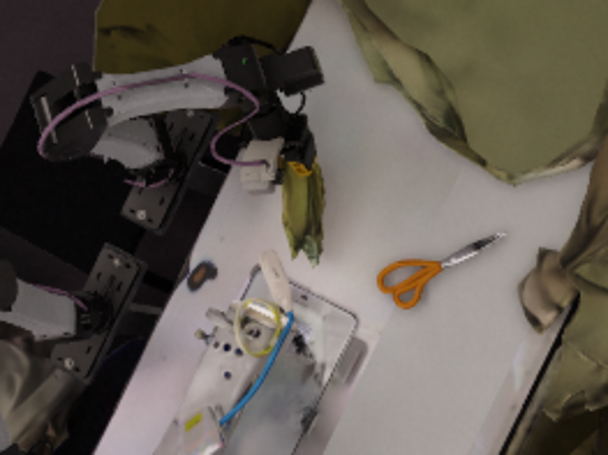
What is the depth value of the orange handled scissors at pixel (435, 266)? A rough figure will do.

7 ft.

Could you estimate how far the olive-green slab at pixel (516, 10) is from the camera? A rough figure will do.

7 ft.

How far into the scene is the spot at pixel (236, 391), counting from the camera? A rough figure will do.

7 ft.

